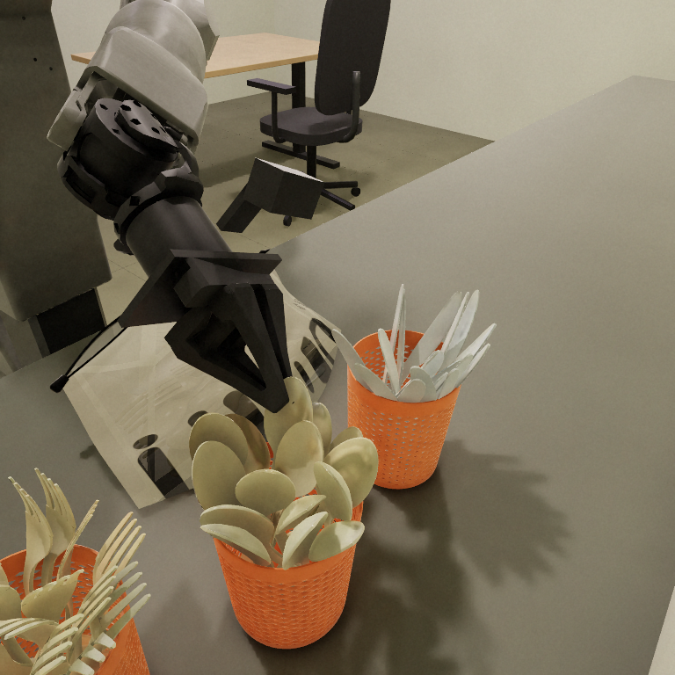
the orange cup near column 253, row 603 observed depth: 31.1 cm
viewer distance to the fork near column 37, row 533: 27.8 cm
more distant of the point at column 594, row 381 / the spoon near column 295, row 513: the point at column 594, row 381
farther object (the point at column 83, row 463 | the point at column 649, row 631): the point at column 83, row 463
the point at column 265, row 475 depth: 28.7 cm
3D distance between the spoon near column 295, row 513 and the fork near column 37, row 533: 13.8 cm
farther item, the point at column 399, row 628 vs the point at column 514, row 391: the point at column 514, row 391
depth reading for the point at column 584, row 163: 117.5 cm
